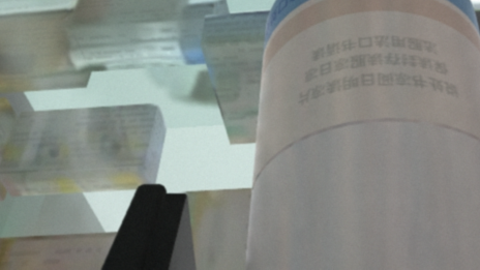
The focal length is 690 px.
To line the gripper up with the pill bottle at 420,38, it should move 0.6cm to the right and 2.7cm up.
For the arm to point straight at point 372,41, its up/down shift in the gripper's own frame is 2.8cm up.
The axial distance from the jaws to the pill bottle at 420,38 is 1.6cm.
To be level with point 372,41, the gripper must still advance 1.4cm.
